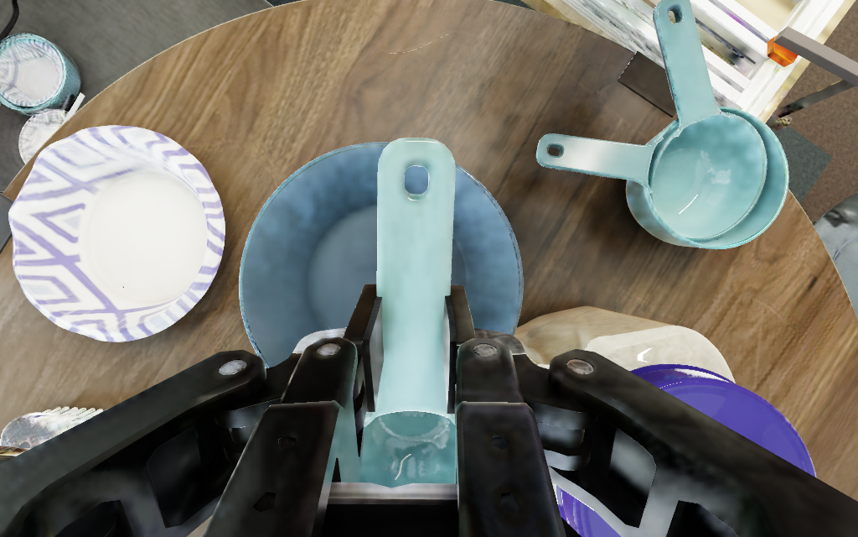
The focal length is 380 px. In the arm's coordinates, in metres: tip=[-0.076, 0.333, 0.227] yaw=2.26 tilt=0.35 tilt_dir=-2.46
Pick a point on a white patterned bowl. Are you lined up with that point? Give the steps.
White patterned bowl: pixel (131, 208)
Going straight down, the gripper lands at: (422, 287)
Error right in the picture ≈ -0.229 m
Error up in the picture ≈ 0.063 m
Picture right, in the arm's axes = (cos(yaw), sin(yaw)) = (cos(2.26), sin(2.26)) = (-0.636, 0.772)
Picture up, in the arm's axes = (-sin(yaw), cos(yaw)) = (-0.772, -0.636)
Move = error right × picture right + error up × picture up = -0.229 × (-0.636, 0.772) + 0.063 × (-0.772, -0.636) = (0.097, -0.217) m
New position = tip + move = (-0.076, 0.333) + (0.097, -0.217) = (0.021, 0.116) m
Distance to move = √(0.097² + (-0.217)²) = 0.238 m
Lined up (within 0.02 m)? 0.238 ≥ 0.02, so no
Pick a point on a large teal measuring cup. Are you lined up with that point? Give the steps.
Large teal measuring cup: pixel (599, 164)
Going straight down, the gripper lands at: (422, 287)
Error right in the picture ≈ 0.116 m
Error up in the picture ≈ 0.082 m
Picture right, in the arm's axes = (cos(yaw), sin(yaw)) = (cos(2.26), sin(2.26)) = (-0.636, 0.772)
Picture up, in the arm's axes = (-sin(yaw), cos(yaw)) = (-0.772, -0.636)
Move = error right × picture right + error up × picture up = 0.116 × (-0.636, 0.772) + 0.082 × (-0.772, -0.636) = (-0.137, 0.037) m
New position = tip + move = (-0.076, 0.333) + (-0.137, 0.037) = (-0.213, 0.370) m
Distance to move = √((-0.137)² + 0.037²) = 0.142 m
Lined up (within 0.02 m)? 0.142 ≥ 0.02, so no
